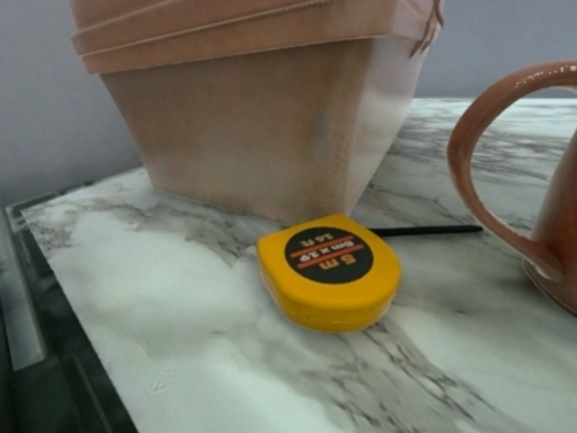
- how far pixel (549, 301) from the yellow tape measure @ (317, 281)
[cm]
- approximately 10.3 centimeters
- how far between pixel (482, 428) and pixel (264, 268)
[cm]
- approximately 8.6 centimeters
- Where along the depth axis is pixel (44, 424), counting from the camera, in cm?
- approximately 5.9 centimeters
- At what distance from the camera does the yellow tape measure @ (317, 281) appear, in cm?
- approximately 9.1 centimeters
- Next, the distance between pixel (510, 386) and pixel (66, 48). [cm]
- approximately 44.9 centimeters
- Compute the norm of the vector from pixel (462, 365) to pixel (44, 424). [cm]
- approximately 14.6 centimeters
